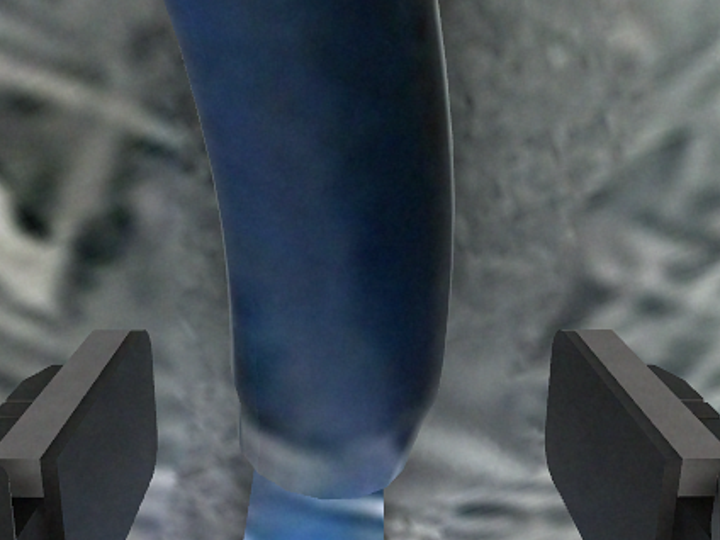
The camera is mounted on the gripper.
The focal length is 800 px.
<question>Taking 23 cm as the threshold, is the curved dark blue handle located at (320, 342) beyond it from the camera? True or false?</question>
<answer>false</answer>
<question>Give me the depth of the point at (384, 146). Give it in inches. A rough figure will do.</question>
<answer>I'd estimate 4 in.</answer>
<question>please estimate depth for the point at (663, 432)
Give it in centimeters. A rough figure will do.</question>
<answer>The camera is 8 cm from the point at (663, 432).</answer>
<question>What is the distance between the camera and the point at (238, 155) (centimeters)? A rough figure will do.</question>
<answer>It's roughly 10 cm from the lens.</answer>
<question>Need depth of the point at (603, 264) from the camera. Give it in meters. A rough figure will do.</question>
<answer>About 0.14 m.</answer>
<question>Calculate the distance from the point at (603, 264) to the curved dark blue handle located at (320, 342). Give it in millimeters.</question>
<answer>My estimate is 56 mm.</answer>
